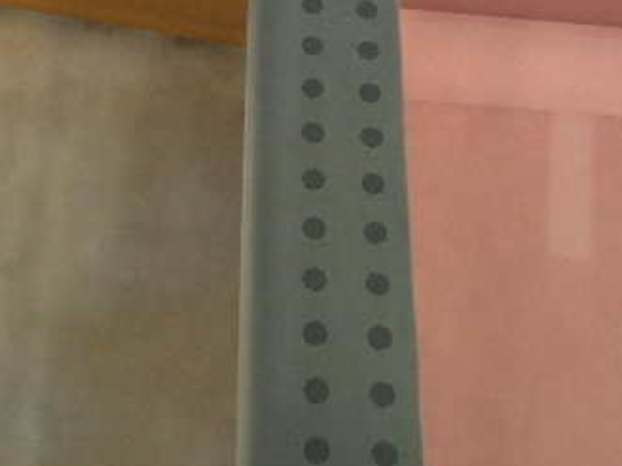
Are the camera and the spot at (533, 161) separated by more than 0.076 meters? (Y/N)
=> Y.
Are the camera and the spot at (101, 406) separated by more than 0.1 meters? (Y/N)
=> Y.
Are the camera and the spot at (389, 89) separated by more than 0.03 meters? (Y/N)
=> Y.
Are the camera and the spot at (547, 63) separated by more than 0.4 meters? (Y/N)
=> N.
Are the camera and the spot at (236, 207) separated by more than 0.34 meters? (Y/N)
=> N.
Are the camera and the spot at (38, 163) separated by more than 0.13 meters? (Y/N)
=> Y.
